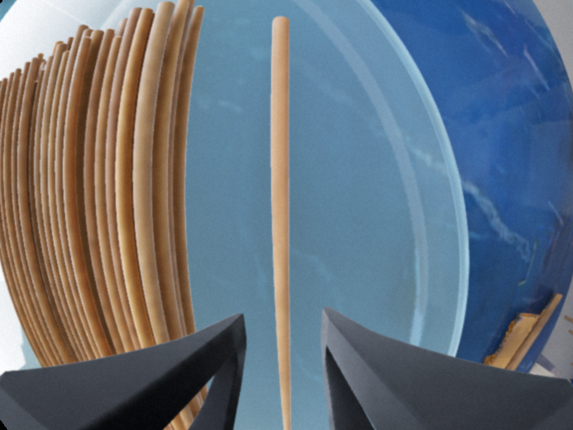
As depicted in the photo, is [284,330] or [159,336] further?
[284,330]

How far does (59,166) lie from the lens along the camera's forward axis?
84 millimetres

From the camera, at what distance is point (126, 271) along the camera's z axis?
3.26 inches

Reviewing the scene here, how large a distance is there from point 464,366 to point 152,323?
0.344ft

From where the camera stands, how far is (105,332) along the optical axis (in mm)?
101

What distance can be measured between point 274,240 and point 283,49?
7.9 centimetres

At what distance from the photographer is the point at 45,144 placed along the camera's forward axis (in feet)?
0.270

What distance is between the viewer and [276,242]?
101 mm

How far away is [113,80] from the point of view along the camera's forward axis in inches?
2.98

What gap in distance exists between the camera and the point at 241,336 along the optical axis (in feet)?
0.252

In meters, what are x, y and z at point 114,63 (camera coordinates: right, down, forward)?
(-0.075, -0.065, 0.076)

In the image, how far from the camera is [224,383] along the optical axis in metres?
0.062

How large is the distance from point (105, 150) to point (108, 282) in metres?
0.059

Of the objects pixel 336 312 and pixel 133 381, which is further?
pixel 336 312

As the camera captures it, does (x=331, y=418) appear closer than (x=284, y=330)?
Yes

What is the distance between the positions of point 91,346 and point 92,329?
0.119ft

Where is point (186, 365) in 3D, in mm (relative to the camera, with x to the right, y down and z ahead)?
(-18, 27, 37)
